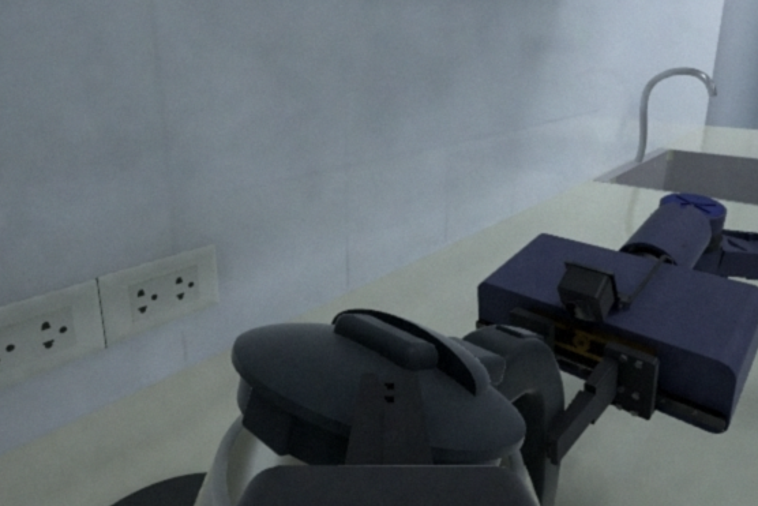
Prompt: Looking at the image, does the point at x=17, y=283 sit to the right of the end effector? Yes or no?
Response: No.

Prompt: Measured only along the gripper's pointing direction, how far away from the fingertips is the point at x=117, y=216? Reply in plain English.
Response: 354 millimeters in the pointing direction.

Prompt: After going 670 millimeters forward, am I still short of the point at x=17, y=283? Yes or no?
Response: No.

Prompt: With respect to the gripper, is the point at x=117, y=216 located on the left or on the right? Reply in plain English.
Response: That's left.

